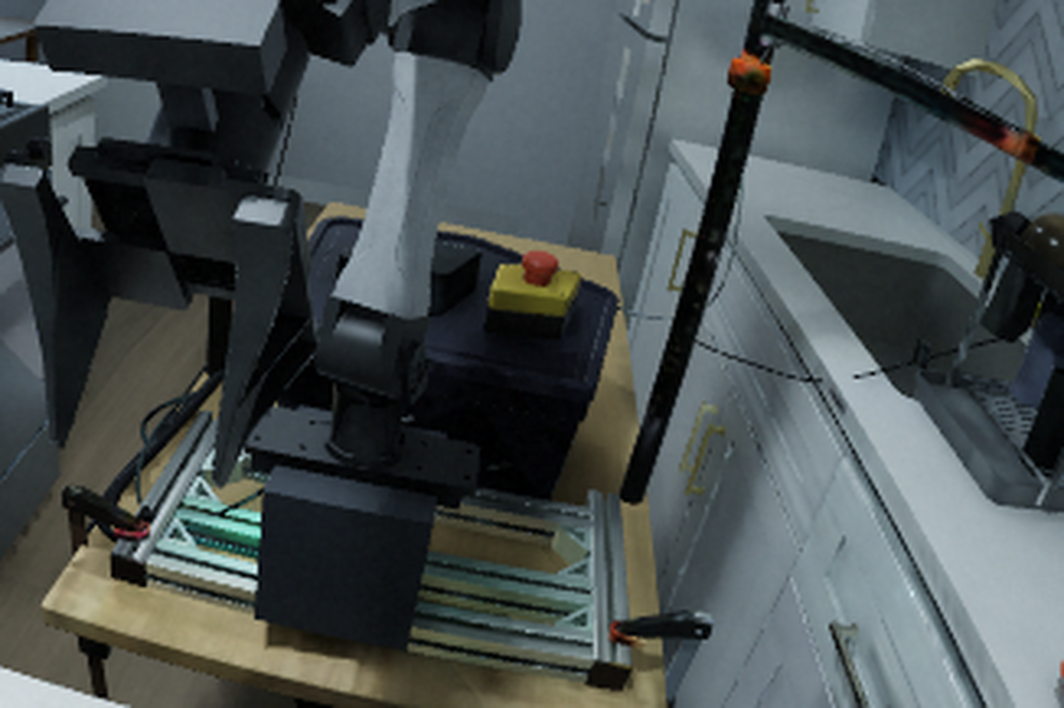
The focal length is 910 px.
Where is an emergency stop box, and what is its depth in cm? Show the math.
Location: (530, 285)
Endpoints: (489, 287), (574, 302)
Size in the image = √((574 − 489)² + (302 − 287)²) = 86 px
Actual size ≈ 9.7 cm
Distance from the camera = focal length × actual size ÷ size in the image = 910 × 9.7 ÷ 86 = 102.6 cm
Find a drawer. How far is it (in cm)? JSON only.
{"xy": [794, 703], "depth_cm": 94.7}
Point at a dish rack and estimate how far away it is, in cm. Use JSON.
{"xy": [974, 422], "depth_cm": 95.1}
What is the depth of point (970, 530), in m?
0.767
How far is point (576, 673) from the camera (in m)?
0.792
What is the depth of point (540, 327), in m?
1.005
